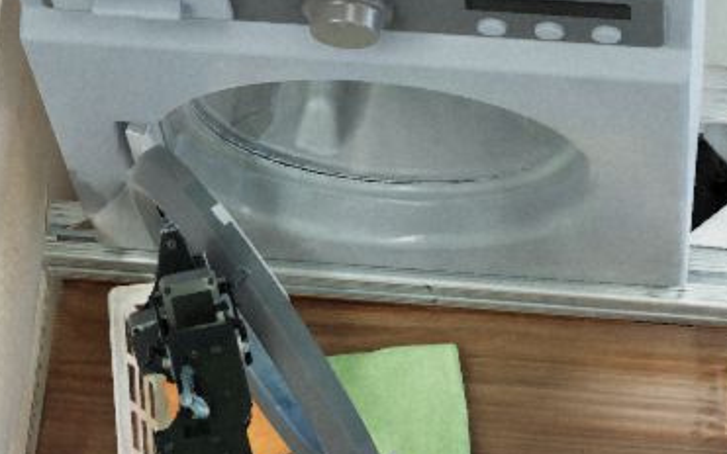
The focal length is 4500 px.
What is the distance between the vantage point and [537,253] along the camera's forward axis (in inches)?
108.91

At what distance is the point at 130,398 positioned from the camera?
284.1cm

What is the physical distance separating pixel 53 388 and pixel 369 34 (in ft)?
1.608

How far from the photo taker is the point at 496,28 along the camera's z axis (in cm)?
246.3

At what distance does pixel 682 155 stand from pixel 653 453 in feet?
0.927

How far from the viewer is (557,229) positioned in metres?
2.723

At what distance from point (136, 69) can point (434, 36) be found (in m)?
0.175

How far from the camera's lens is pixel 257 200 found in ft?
9.063

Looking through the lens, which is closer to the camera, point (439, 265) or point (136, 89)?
point (136, 89)

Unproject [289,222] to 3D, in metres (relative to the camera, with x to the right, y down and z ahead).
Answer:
(-0.046, -0.003, 2.771)

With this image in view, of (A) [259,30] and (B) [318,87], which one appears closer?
(A) [259,30]

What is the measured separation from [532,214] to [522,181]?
0.070 ft

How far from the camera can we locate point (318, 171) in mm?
2767

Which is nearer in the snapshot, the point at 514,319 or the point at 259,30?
the point at 259,30

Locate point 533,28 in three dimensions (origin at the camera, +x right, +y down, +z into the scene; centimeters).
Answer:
(9.4, -10.9, 246.8)

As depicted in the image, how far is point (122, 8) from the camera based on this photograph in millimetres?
2466

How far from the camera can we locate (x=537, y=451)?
2.810 m

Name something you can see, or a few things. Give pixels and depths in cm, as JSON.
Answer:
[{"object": "white basket", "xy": [120, 357], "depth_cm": 279.2}, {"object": "washing machine dial", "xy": [365, 24], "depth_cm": 244.1}]
